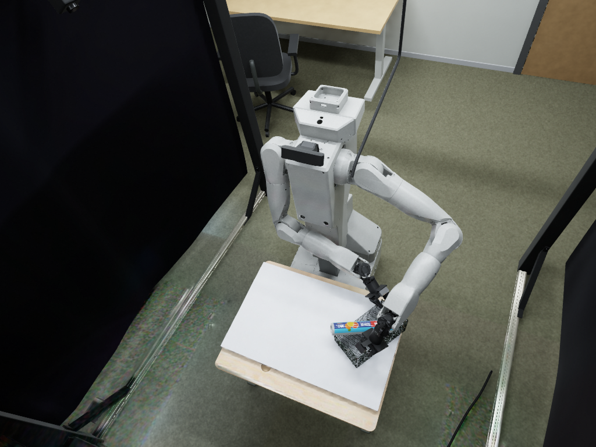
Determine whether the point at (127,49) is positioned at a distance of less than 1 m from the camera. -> nope
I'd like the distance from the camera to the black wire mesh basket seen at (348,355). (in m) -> 1.88
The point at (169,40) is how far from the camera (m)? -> 2.02
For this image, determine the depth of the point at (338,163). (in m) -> 1.71
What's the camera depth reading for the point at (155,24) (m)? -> 1.91
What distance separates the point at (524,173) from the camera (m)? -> 3.14
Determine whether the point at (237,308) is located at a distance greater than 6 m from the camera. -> nope
